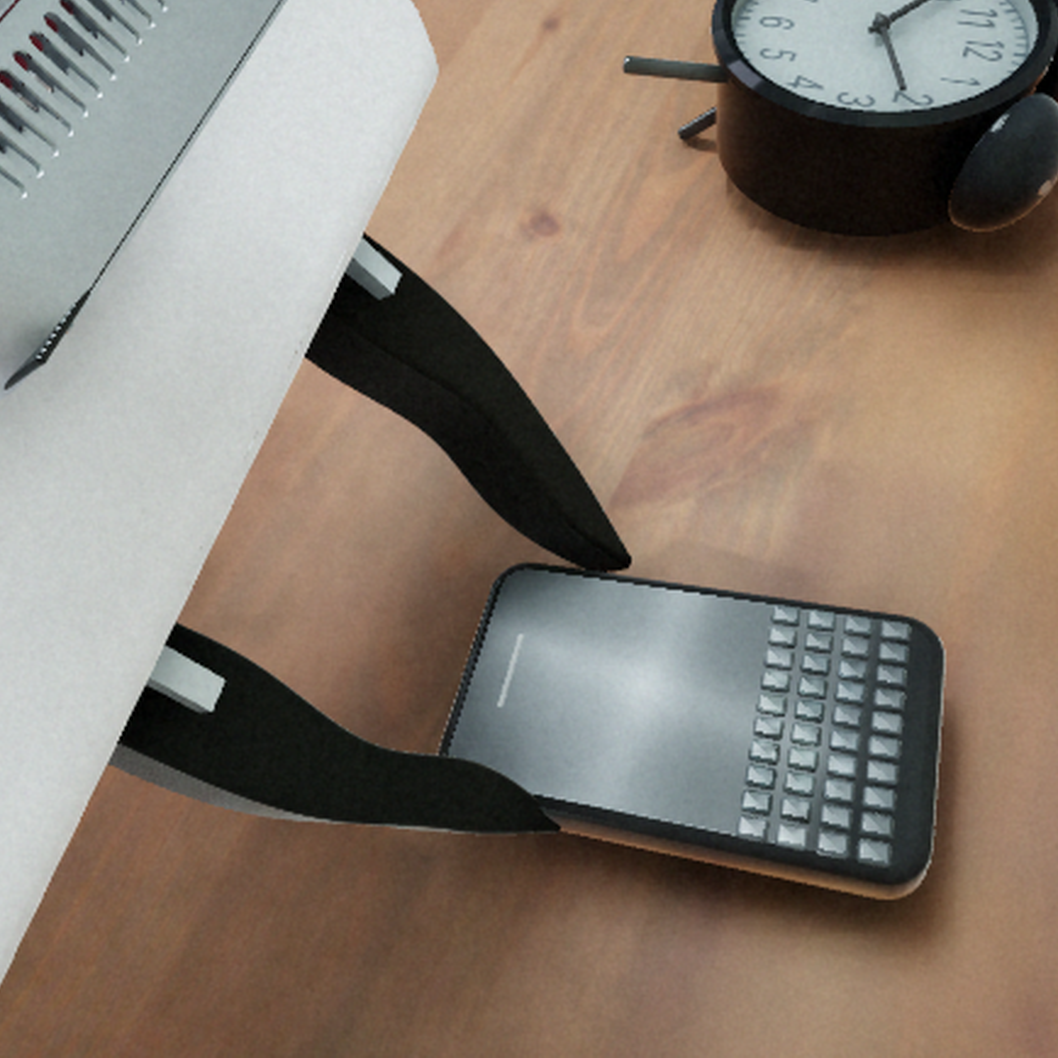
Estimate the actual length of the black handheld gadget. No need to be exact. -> It measures roughly 10 centimeters.
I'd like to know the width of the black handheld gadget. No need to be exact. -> 6 centimeters wide.
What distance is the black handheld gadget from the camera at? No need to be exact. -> It's 22 centimeters away.
